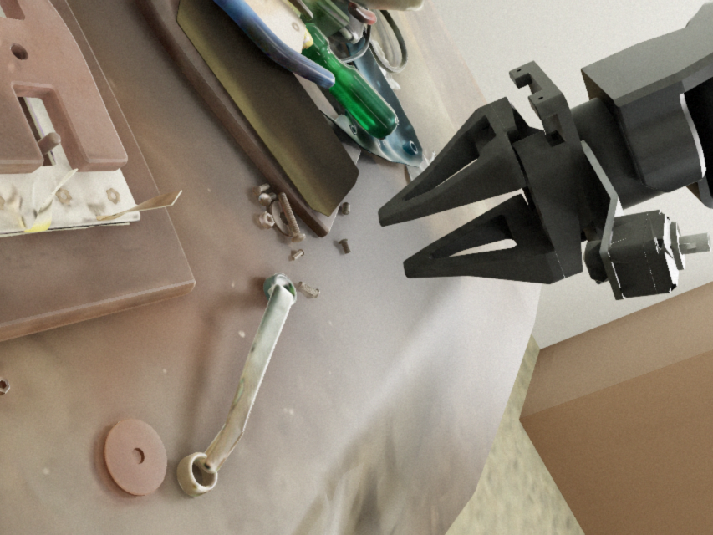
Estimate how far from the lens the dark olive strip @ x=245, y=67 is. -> About 0.476 m.
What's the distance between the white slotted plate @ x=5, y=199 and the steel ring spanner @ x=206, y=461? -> About 0.130 m.
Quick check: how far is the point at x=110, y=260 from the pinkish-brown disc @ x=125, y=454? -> About 0.080 m.
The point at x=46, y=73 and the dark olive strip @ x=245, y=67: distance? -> About 0.169 m.
